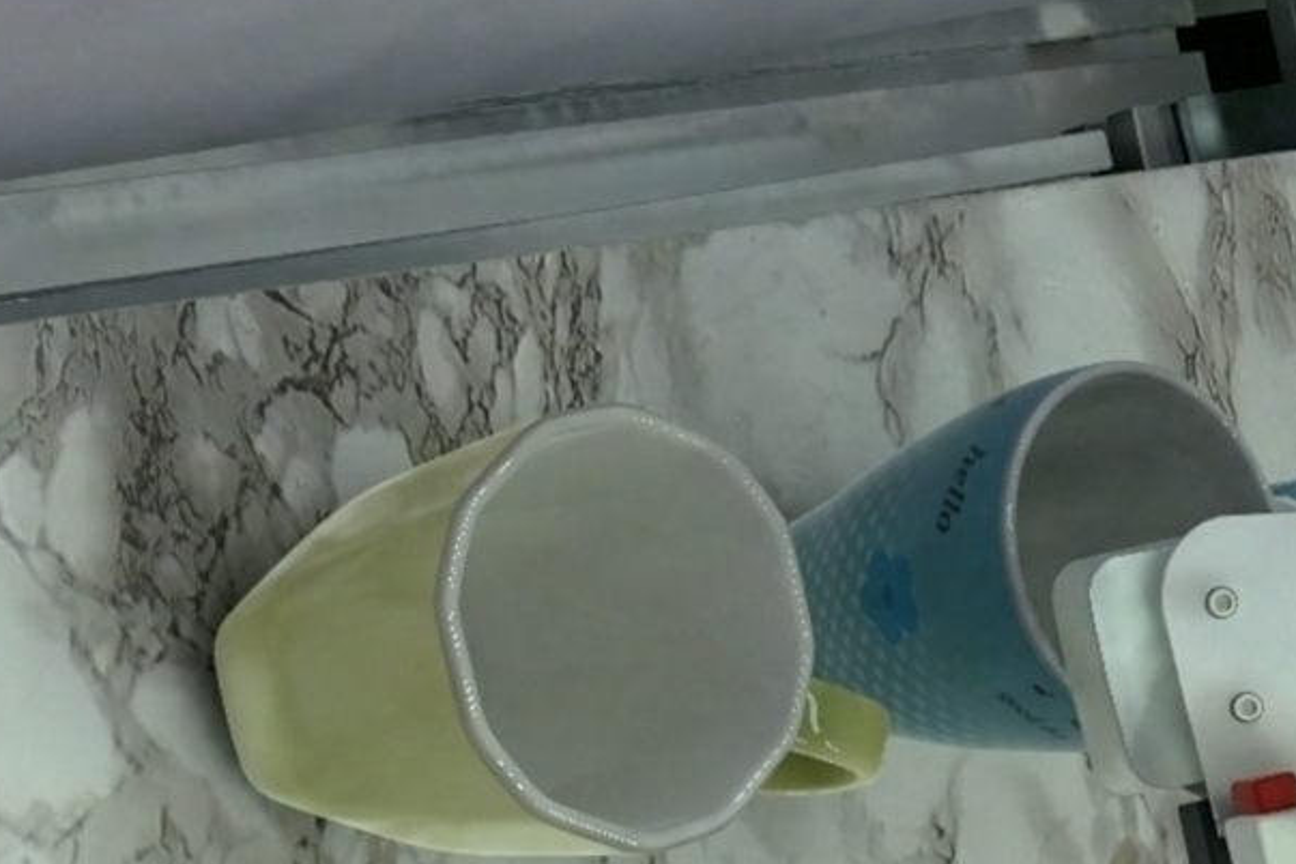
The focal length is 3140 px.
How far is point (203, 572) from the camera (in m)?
0.655
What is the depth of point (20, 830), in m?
0.625
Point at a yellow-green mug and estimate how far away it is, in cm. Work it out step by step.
Location: (508, 598)
Edge pixels: (238, 755), (799, 568)
Span in the image = sqrt((799 - 238)**2 + (755 - 568)**2) = 591 px
Physical span ~ 12.4 cm
Depth = focal length * physical span / span in the image = 3140 * 12.4 / 591 = 65.9 cm
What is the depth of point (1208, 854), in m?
0.534
